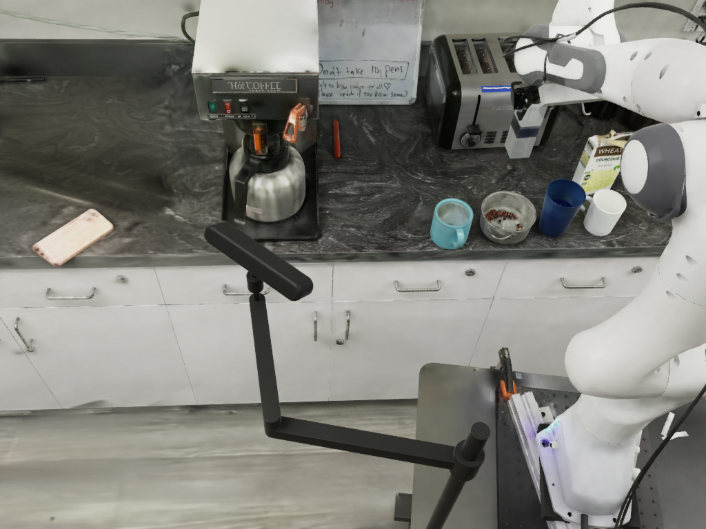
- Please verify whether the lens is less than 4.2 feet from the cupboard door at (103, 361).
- no
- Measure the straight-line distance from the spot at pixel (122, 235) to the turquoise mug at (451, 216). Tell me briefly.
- Going straight from the spot at pixel (122, 235) to the turquoise mug at (451, 216) covers 2.4 feet.
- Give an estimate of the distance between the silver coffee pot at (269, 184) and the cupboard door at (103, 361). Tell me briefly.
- Straight-line distance, the silver coffee pot at (269, 184) to the cupboard door at (103, 361): 2.5 feet.
